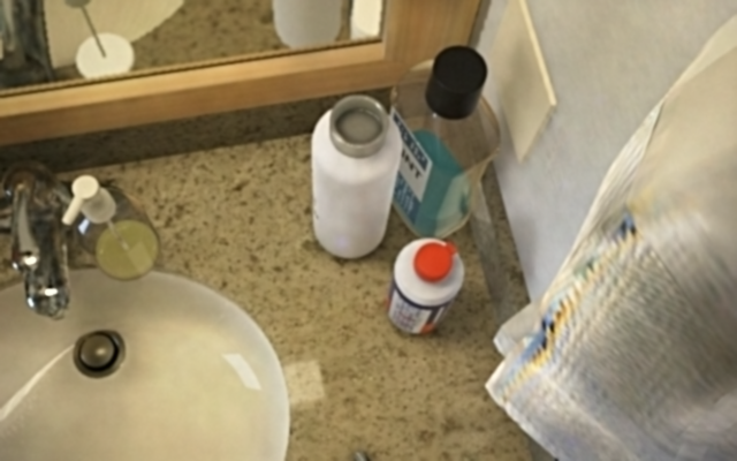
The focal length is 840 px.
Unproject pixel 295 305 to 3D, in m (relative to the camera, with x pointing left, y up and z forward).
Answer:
(0.077, -0.079, 0.883)

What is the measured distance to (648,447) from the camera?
42.4cm

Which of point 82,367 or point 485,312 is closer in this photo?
point 485,312

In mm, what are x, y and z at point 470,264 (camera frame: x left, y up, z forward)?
(-110, -37, 909)

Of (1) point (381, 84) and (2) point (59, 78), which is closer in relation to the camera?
(2) point (59, 78)

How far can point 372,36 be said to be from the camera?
2.667 ft

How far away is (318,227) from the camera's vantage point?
2.842ft

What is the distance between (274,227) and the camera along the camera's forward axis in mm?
912

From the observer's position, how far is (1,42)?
2.318 ft

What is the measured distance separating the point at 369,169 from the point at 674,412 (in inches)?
14.59

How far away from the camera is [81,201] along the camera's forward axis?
72.4 cm

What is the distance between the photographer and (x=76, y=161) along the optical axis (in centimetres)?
90.1

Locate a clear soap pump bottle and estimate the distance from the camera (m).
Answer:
[96,224], 0.772 m

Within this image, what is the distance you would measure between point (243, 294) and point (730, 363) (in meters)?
0.61

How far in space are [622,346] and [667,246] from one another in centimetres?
8.0

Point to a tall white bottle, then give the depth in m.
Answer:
[357,175], 0.706 m

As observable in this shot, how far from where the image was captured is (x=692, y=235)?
1.045 ft

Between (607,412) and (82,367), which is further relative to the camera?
(82,367)

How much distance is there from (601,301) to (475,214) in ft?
1.65
